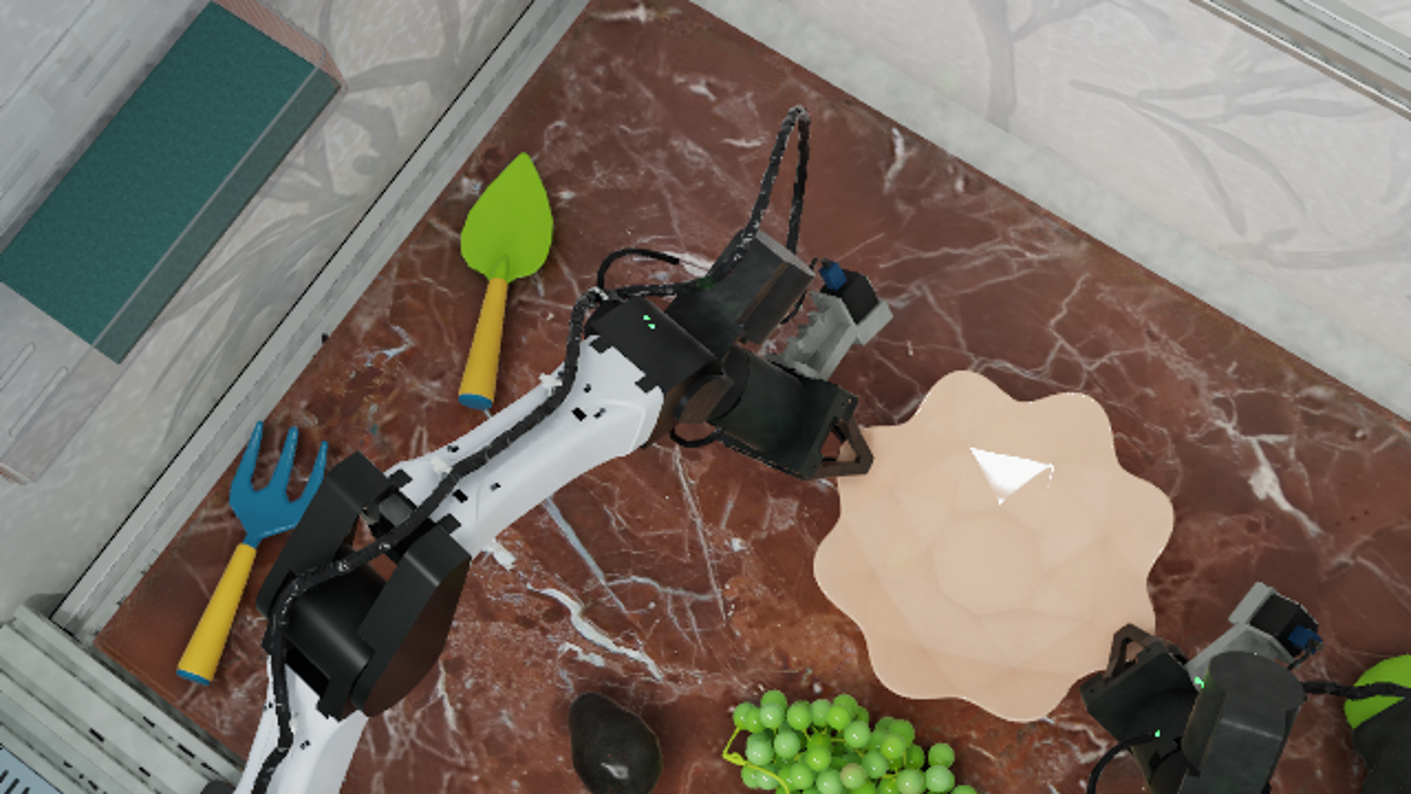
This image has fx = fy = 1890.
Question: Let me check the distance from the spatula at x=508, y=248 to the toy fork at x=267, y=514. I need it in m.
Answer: 0.28 m

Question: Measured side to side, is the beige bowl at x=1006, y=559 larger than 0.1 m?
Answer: yes

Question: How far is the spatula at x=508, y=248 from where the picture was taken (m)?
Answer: 1.51 m

